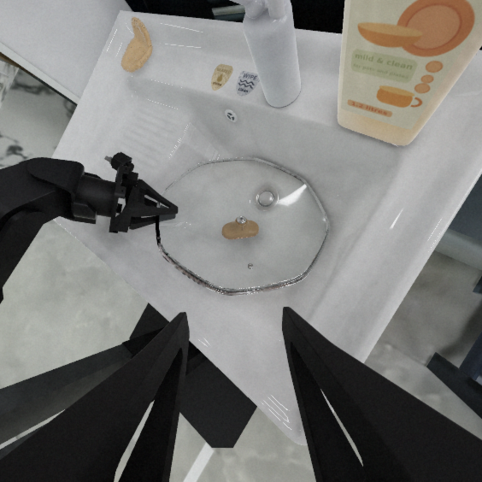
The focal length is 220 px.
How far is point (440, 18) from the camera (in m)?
0.14
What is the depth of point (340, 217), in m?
0.39
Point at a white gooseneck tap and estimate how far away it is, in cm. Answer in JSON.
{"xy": [270, 39], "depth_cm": 23.7}
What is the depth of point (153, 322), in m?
0.97
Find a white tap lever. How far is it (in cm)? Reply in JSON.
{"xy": [255, 8], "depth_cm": 22.5}
